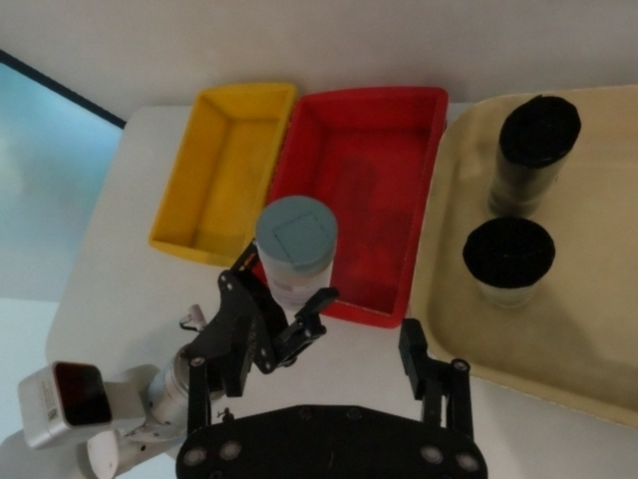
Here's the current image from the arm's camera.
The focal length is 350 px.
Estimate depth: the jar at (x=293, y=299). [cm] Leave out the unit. 24.3
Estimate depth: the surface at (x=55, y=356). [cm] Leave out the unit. 64.3
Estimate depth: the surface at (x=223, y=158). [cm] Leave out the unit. 56.5
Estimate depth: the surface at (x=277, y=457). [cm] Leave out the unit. 10.4
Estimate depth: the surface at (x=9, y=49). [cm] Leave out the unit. 63.4
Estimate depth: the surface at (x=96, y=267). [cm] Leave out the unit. 65.3
